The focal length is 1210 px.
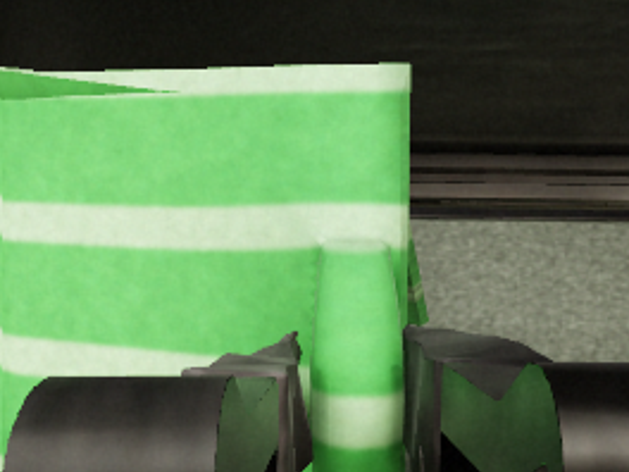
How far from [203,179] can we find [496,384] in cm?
8.5

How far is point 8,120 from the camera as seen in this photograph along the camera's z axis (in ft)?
0.744

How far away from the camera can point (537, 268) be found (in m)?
0.531

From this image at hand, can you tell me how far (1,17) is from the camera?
0.376 meters

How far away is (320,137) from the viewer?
194mm

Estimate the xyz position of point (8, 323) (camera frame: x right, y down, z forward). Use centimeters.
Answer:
(-5.9, 1.7, 23.2)

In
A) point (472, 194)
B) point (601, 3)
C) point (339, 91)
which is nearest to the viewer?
point (339, 91)

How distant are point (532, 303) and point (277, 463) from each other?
38.5 cm

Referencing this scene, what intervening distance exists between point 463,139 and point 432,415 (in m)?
0.357

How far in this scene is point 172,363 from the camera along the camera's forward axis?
214 millimetres

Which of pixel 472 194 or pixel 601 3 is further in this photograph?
pixel 472 194

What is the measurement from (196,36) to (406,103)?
0.210 meters

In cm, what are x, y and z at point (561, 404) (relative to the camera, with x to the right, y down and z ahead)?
(2.2, 1.5, 10.6)

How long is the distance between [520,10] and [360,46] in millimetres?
56

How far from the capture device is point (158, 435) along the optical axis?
0.344 feet

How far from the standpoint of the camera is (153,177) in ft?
0.698

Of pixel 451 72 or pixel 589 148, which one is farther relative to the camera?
pixel 589 148

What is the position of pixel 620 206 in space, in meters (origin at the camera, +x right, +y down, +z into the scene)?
(0.134, -0.013, 0.531)

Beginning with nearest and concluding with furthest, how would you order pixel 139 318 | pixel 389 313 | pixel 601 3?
pixel 389 313 → pixel 139 318 → pixel 601 3

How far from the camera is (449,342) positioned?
16.3cm

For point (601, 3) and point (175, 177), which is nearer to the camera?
point (175, 177)

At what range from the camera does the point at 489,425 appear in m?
0.129

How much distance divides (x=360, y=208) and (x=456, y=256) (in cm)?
35.1
